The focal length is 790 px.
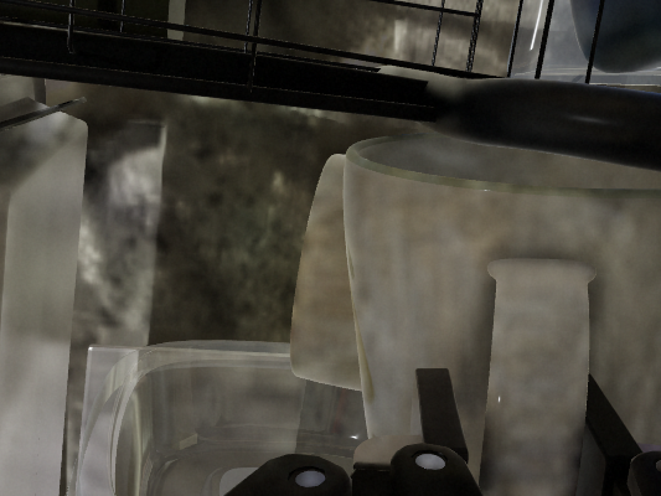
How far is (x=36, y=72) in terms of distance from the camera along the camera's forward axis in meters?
0.18

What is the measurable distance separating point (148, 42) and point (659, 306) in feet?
0.44

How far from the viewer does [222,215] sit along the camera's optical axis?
419mm

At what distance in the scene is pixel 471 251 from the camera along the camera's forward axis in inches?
6.64

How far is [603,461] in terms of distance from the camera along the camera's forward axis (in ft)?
0.43

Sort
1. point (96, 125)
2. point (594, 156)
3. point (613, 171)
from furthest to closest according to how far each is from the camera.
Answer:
point (96, 125)
point (613, 171)
point (594, 156)

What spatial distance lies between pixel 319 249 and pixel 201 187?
0.14 m

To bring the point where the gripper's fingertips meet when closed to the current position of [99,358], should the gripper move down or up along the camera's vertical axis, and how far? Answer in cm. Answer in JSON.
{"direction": "down", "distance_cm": 2.5}

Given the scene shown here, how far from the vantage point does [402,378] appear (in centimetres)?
19.3

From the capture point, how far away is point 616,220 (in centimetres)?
16.0

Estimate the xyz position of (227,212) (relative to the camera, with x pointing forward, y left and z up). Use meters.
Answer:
(0.419, 0.055, 0.019)

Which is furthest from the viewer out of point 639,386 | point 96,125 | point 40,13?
point 96,125

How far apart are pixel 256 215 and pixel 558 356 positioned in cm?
29.3

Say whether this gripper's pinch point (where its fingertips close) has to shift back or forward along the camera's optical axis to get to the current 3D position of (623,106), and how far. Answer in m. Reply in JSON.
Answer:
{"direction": "back", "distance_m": 0.021}

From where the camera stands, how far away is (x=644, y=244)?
0.530 feet

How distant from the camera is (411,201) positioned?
176 millimetres

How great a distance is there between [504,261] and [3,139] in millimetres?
151

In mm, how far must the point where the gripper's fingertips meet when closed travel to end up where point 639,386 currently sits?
34

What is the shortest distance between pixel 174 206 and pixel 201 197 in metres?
0.01

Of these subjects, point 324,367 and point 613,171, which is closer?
point 613,171

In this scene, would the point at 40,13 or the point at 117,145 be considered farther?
the point at 117,145

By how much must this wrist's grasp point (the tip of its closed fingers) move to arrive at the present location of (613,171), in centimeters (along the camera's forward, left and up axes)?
(8.1, -5.4, 5.9)

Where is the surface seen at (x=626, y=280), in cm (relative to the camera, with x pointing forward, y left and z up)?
(16.3, -6.1, -0.7)

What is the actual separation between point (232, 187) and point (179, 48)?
21.9 centimetres

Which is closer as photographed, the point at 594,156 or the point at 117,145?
the point at 594,156

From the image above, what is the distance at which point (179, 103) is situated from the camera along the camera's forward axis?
40.2 centimetres

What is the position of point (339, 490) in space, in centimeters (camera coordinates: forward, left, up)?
(11.4, -0.1, -3.5)
